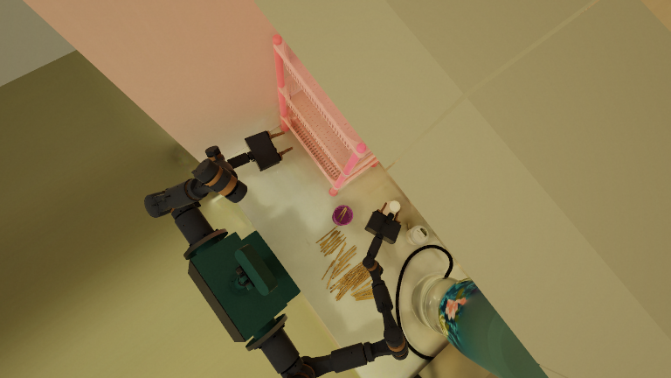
Is the black braided hose at pixel column 438, row 247 less than 3 meters away from where the picture was taken? Answer in JSON.
Answer:
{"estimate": true}
Say whether the surface at column 280, row 108 is located less than 0.96 meters from the camera that shot this. Answer in JSON.
Answer:
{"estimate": false}
How far does the surface at column 182, row 229 lie from the point of view of this shot (metres)? Answer in JSON.
Answer:
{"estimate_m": 1.061}
Find the depth of the surface at column 518, row 347. In metres, please. Answer in JSON.
Answer:
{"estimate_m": 0.788}
Can you estimate how far the black braided hose at pixel column 438, row 247 is from the surface at column 266, row 132 (metres)? Answer in JSON.
Answer:
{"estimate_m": 0.934}
